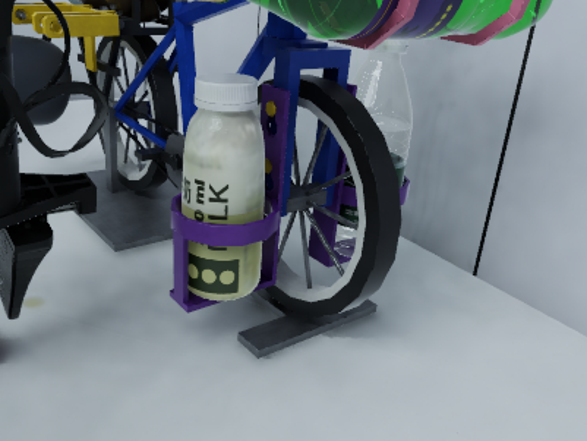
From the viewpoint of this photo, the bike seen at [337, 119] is 15 inches away.
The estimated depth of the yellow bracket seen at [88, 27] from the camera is 20 inches.
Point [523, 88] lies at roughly 19 inches from the camera.
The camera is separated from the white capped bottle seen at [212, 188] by 14 inches.
